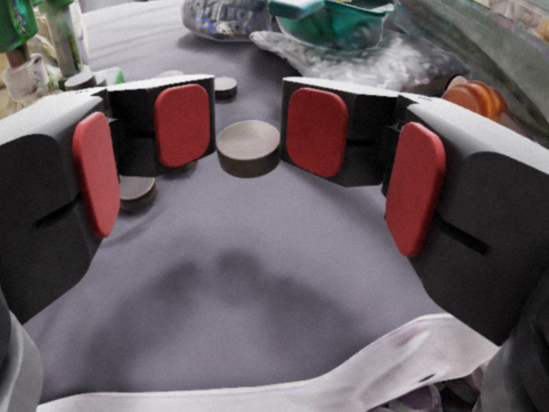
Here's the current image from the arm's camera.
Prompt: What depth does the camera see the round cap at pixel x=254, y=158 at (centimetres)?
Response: It's 14.1 cm away.

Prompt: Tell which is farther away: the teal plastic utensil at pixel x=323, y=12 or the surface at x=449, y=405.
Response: Probably the teal plastic utensil at pixel x=323, y=12.

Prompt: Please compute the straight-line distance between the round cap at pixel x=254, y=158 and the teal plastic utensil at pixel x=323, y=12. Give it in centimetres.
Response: The distance is about 25.2 cm.

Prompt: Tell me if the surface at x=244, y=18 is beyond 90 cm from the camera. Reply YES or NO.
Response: NO

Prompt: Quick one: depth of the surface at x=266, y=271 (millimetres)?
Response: Close to 179 mm.

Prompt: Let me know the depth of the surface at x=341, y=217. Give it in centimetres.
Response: Looks like 20.8 cm.

